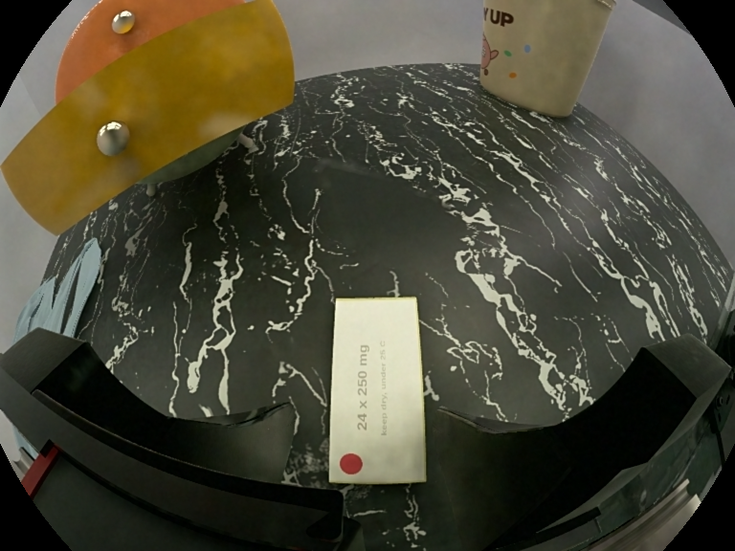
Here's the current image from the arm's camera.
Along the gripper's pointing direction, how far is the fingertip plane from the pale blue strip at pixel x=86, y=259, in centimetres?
13 cm
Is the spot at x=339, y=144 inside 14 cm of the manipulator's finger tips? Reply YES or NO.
NO
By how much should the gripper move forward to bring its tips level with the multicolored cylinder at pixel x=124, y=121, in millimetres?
45 mm
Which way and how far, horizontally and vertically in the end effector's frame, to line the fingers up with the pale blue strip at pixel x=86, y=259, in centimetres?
36 cm left / 3 cm up
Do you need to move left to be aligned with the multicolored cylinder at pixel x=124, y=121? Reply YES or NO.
YES
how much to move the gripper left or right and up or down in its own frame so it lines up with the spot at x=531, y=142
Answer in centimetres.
22 cm right / 15 cm up
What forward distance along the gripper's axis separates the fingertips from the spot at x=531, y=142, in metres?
0.26 m
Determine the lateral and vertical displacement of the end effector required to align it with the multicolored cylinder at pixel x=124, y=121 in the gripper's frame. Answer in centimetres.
14 cm left / 15 cm up
